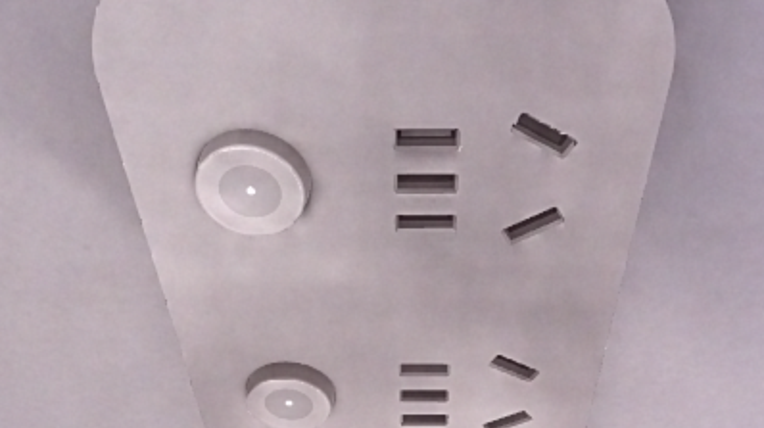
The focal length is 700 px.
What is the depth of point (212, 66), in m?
0.080
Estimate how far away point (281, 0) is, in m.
0.075
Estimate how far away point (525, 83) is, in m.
0.080
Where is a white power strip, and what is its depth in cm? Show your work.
Pixel: (436, 194)
Opposite edges: (165, 300), (654, 149)
Size in pixels = √((654 − 165)² + (300 − 149)²) = 512 px
Real size ≈ 7.1 cm
Distance from the camera = focal length × real size ÷ size in pixels = 700 × 7.1 ÷ 512 = 9.7 cm
